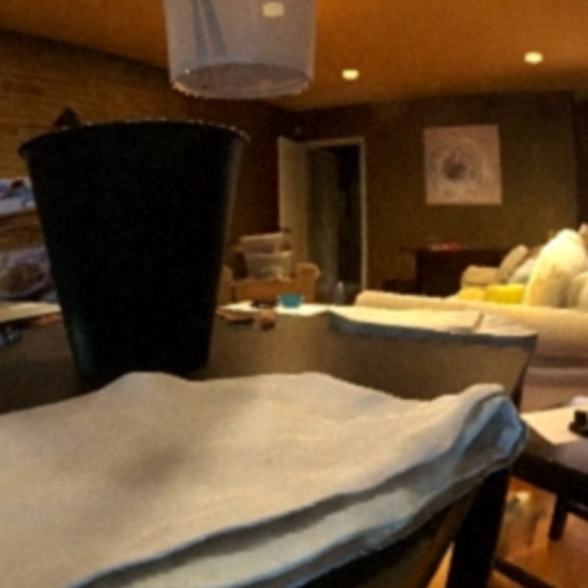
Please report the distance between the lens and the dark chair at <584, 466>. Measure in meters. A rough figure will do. The dark chair at <584, 466> appears at a camera distance of 1.00m.
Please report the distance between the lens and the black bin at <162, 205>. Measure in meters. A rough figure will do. The black bin at <162, 205> appears at a camera distance of 0.53m.
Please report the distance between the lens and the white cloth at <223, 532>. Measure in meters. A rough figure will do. The white cloth at <223, 532> appears at a camera distance of 0.21m.
